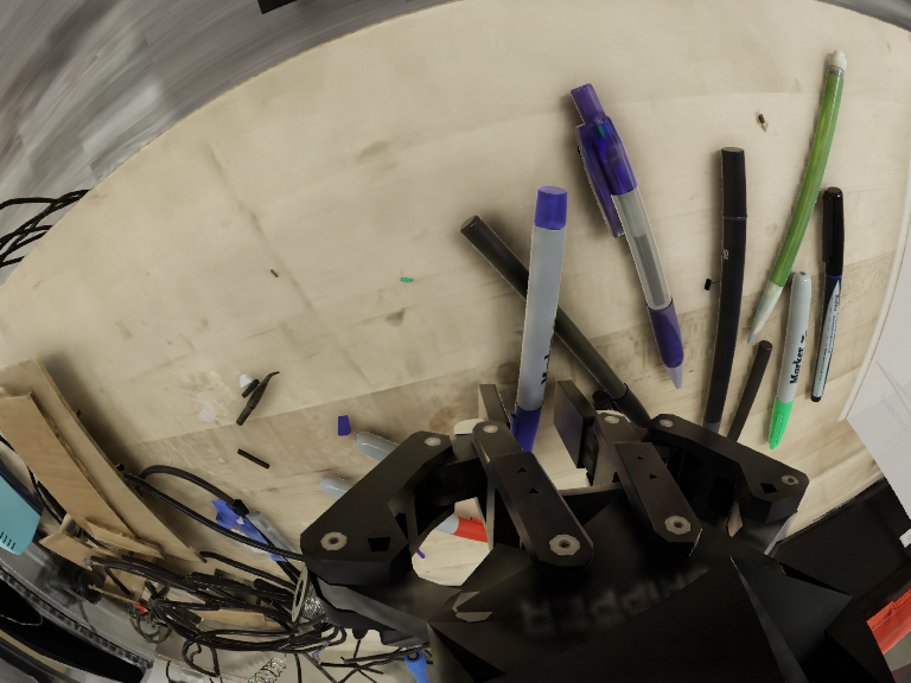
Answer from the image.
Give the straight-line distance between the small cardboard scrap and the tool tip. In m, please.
0.330
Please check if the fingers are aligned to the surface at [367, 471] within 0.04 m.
no
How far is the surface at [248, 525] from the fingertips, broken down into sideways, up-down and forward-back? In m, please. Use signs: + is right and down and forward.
[-0.175, +0.119, +0.043]
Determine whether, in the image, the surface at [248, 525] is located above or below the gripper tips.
below
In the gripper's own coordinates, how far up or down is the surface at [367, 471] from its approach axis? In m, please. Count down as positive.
+0.052
